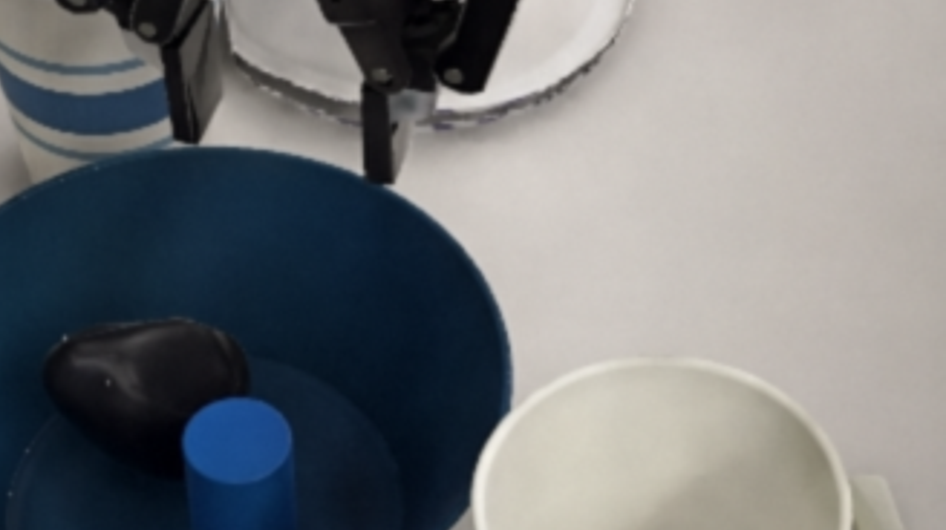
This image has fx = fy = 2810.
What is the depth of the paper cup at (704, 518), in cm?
65.5
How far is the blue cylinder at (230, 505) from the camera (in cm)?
76.2
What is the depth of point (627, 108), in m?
0.93
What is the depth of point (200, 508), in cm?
76.5
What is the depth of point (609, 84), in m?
0.94
